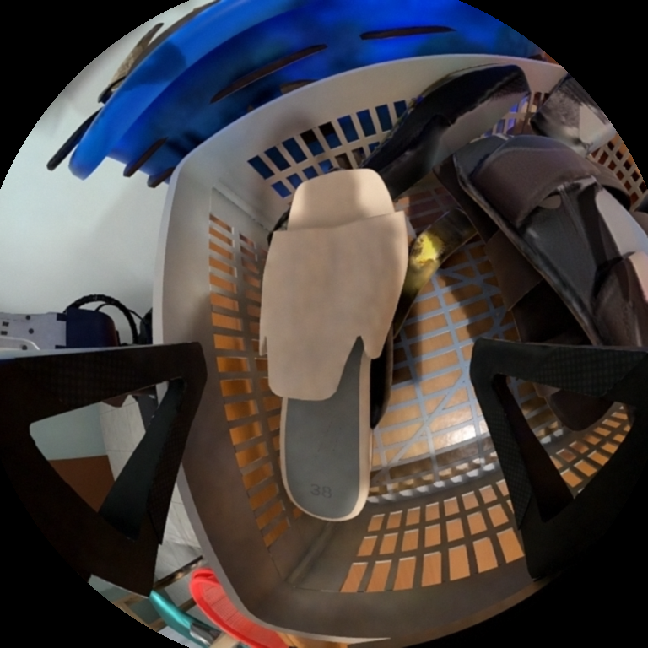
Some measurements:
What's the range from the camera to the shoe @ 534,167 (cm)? 6.8cm
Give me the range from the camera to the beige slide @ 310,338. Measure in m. 0.111m
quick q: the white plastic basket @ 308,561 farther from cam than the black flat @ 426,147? no
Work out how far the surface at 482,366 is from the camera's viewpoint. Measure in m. 0.067m
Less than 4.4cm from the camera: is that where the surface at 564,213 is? no
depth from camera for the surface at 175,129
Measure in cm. 11.9cm
